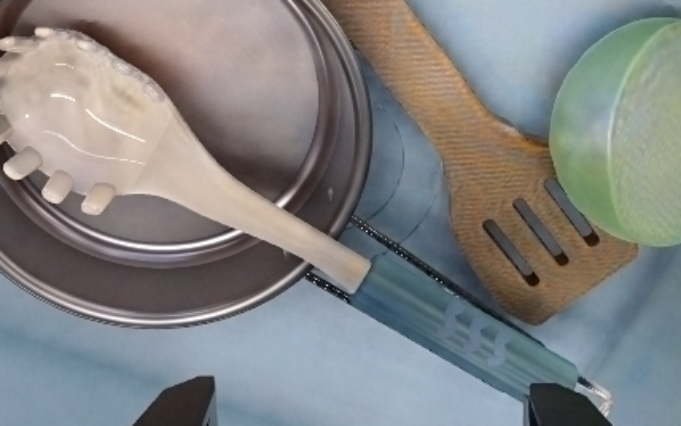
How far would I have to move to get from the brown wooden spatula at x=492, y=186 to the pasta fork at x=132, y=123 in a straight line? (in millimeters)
95 mm
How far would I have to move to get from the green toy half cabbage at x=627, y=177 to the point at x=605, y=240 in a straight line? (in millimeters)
50 mm
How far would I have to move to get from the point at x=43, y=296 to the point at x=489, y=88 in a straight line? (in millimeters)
123 mm
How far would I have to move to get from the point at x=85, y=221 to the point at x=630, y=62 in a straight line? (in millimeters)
144 mm
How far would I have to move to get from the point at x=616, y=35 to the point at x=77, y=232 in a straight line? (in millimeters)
146 mm
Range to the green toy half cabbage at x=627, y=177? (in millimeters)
238 mm
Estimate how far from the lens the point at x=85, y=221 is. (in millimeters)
274 mm
